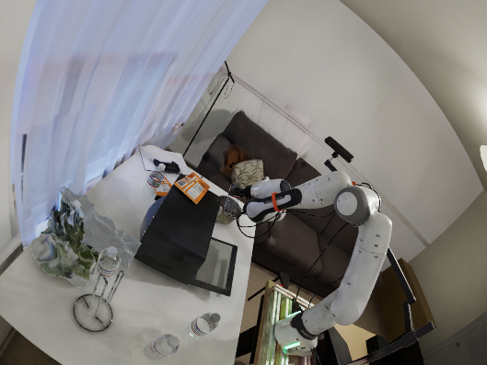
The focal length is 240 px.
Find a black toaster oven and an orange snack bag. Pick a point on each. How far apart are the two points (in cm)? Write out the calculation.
Black toaster oven: at (178, 237), depth: about 71.2 cm
Orange snack bag: at (191, 189), depth: about 89.5 cm
Difference across the image: about 14.4 cm
Depth difference = 89.5 - 71.2 = 18.3 cm
Total distance = sqrt(difference across the image^2 + depth difference^2) = sqrt(14.4^2 + 18.3^2) = 23.3 cm
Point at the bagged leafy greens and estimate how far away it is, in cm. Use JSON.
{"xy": [67, 237], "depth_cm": 61.5}
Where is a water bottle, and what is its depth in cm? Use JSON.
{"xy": [156, 346], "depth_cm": 47.2}
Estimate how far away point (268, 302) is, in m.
0.977
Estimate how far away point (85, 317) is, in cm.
51.9
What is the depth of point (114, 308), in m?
0.600
